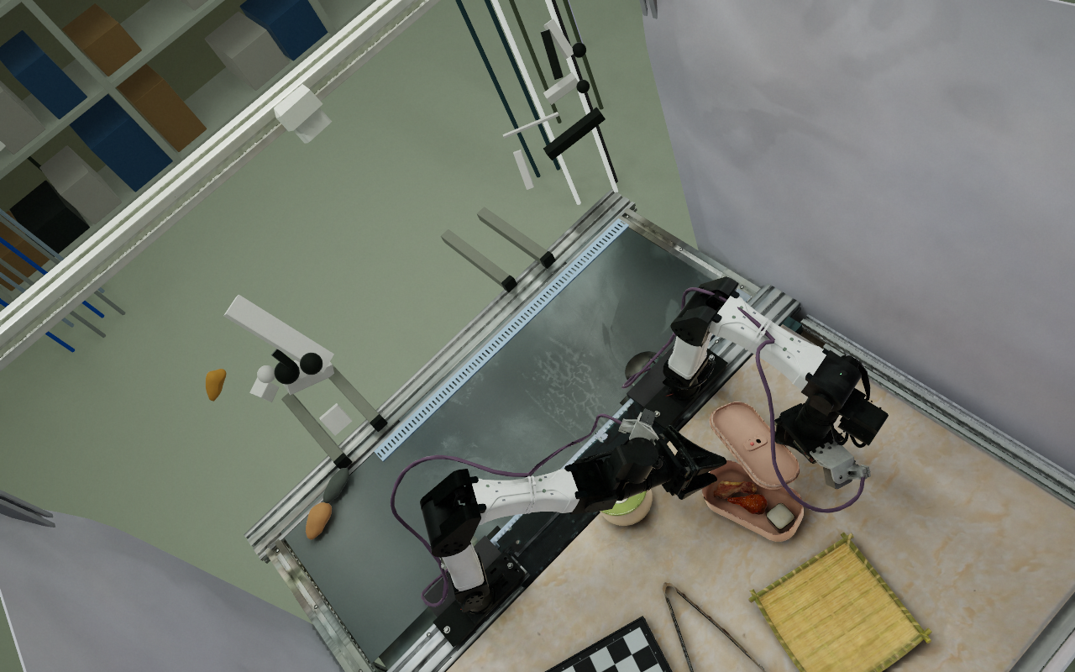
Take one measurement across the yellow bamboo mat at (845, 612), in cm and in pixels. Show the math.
Physical size ~ 21.5 cm
Edges: (787, 654), (886, 583)
Size in pixels = sqrt((886 - 787)**2 + (654 - 583)**2) = 122 px
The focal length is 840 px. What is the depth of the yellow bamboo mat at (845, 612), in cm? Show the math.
Depth = focal length * physical size / size in pixels = 840 * 21.5 / 122 = 148.0 cm
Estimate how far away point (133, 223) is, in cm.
106.1
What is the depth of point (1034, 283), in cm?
122.6
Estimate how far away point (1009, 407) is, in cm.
152.0
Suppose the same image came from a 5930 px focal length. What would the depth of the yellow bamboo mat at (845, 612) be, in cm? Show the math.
Depth = focal length * physical size / size in pixels = 5930 * 21.5 / 122 = 1045.0 cm
